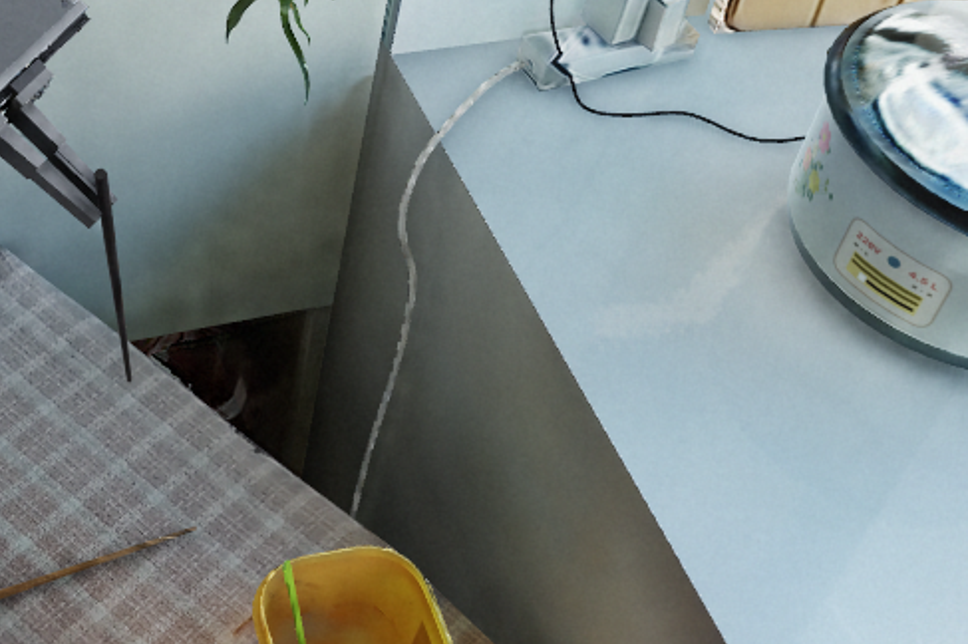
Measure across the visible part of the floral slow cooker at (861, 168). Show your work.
Physical size ≈ 22.4 cm
Opposite edges: (826, 59), (922, 355)
Apparent size = √((922 − 826)² + (355 − 59)²) = 311 px
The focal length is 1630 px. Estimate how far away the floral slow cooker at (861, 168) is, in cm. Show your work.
Depth = focal length × physical size / apparent size = 1630 × 22.4 / 311 = 117.4 cm
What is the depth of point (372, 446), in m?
1.544
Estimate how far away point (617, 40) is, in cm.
137.1
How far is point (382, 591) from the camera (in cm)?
109.6
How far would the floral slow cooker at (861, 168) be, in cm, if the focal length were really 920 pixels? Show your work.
Depth = focal length × physical size / apparent size = 920 × 22.4 / 311 = 66.3 cm
